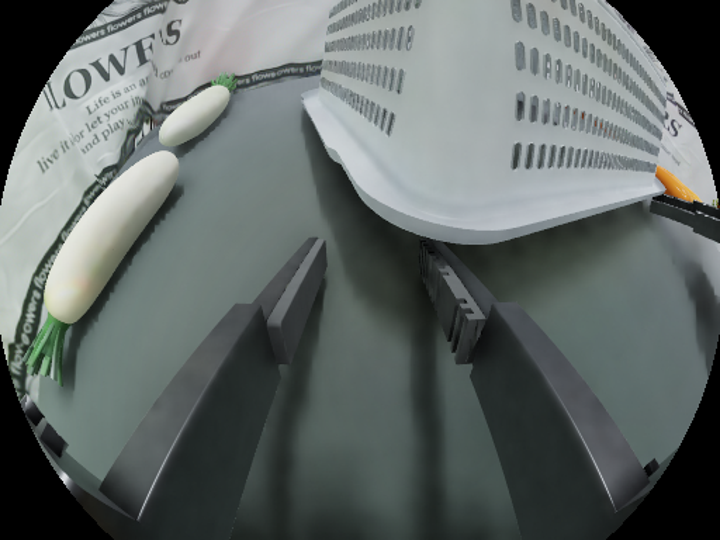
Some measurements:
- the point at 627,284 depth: 0.094 metres
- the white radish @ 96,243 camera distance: 0.084 metres
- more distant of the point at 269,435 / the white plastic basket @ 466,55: the point at 269,435
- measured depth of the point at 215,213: 0.130 metres
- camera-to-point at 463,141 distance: 0.062 metres
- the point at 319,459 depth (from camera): 0.065 metres
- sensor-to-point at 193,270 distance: 0.107 metres
